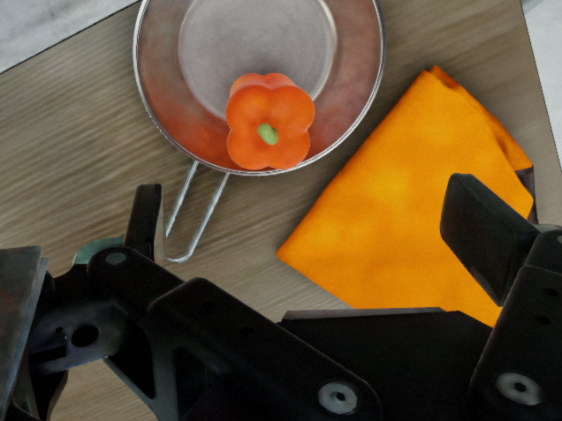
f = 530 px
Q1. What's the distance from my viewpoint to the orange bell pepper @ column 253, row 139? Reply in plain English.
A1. I'd estimate 26.2 cm.

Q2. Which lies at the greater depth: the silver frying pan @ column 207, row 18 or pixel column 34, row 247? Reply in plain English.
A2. Farther: the silver frying pan @ column 207, row 18

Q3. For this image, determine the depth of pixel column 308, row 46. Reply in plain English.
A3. 30.2 cm.

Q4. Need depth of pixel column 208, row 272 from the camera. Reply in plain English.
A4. Looks like 36.4 cm.

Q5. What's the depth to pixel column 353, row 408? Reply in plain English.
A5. Roughly 7.5 cm.

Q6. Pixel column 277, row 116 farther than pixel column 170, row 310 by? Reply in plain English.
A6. Around 16.6 cm, I think.

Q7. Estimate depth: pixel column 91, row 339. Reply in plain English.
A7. 10.3 cm from the camera.

